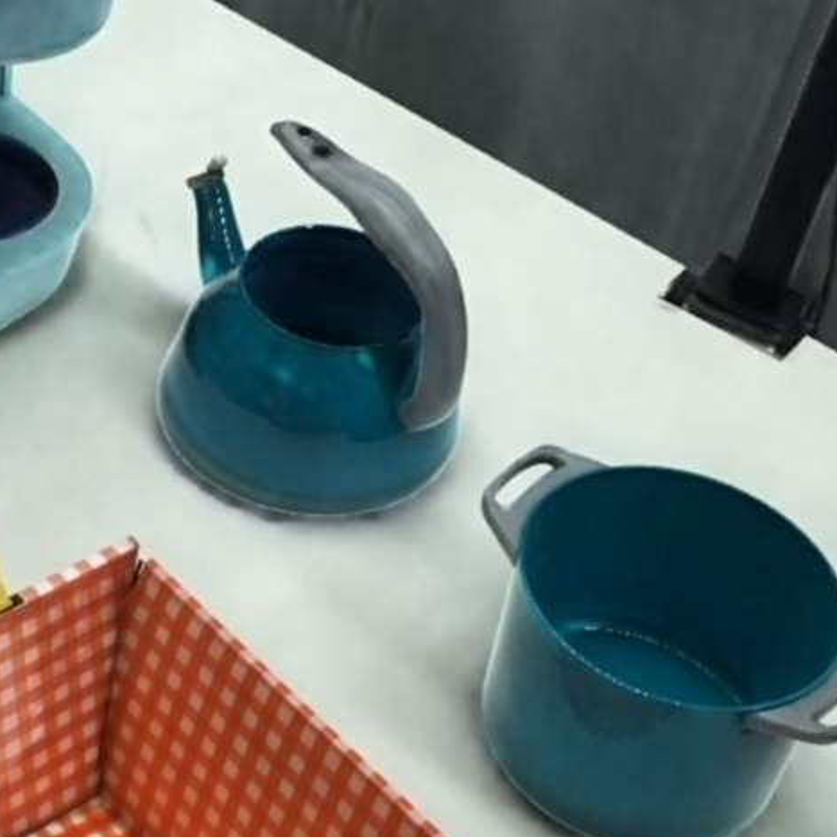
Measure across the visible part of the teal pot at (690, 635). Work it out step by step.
Actual size ≈ 13.4 cm
Edge pixels: (498, 761), (779, 512)
Size in the image = √((779 - 498)² + (761 - 512)²) = 375 px
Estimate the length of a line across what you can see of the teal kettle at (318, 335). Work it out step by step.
Actual size ≈ 14.5 cm
Edge pixels: (293, 514), (345, 150)
Size in the image = √((345 - 293)² + (514 - 150)²) = 368 px
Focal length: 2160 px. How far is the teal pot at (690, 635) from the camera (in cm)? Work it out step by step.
Depth = focal length × actual size / size in the image = 2160 × 13.4 / 375 = 77.2 cm
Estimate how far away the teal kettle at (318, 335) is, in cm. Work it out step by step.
Depth = focal length × actual size / size in the image = 2160 × 14.5 / 368 = 85.1 cm
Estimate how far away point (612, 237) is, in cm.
102.9
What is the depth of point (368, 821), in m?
0.638
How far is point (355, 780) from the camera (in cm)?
64.0
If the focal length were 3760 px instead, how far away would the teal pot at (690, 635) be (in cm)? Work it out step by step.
Depth = focal length × actual size / size in the image = 3760 × 13.4 / 375 = 134.4 cm
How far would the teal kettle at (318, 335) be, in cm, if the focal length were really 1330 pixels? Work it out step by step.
Depth = focal length × actual size / size in the image = 1330 × 14.5 / 368 = 52.4 cm
